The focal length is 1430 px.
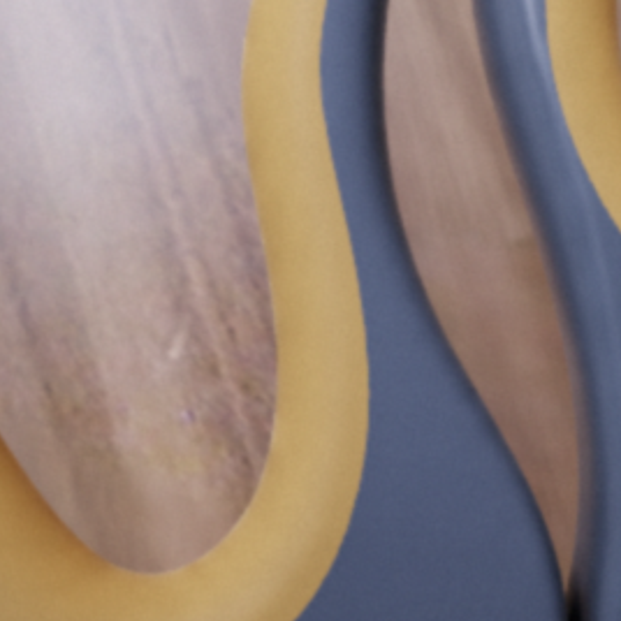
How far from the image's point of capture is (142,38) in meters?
0.22

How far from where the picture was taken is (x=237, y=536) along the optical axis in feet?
0.25

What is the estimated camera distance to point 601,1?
2.81 inches

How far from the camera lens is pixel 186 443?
22.5cm

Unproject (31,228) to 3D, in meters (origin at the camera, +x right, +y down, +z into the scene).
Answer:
(-0.044, -0.013, 0.226)

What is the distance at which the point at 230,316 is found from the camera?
224mm

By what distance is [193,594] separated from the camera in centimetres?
7.5

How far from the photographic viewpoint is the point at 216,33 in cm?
22.3

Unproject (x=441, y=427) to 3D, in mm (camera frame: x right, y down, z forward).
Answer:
(7, 6, 72)

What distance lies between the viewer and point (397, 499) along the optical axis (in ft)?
0.24

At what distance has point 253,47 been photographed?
0.243 ft
